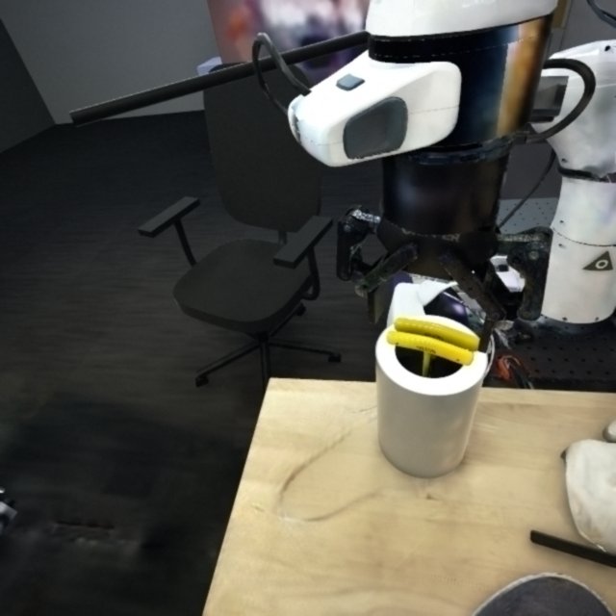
- sensor-to-spot at (256,509) distance: 422 millimeters
- the yellow hex key at pixel (439,349) camera range: 341 millimeters
- the spot at (316,209) observed depth: 1369 millimeters
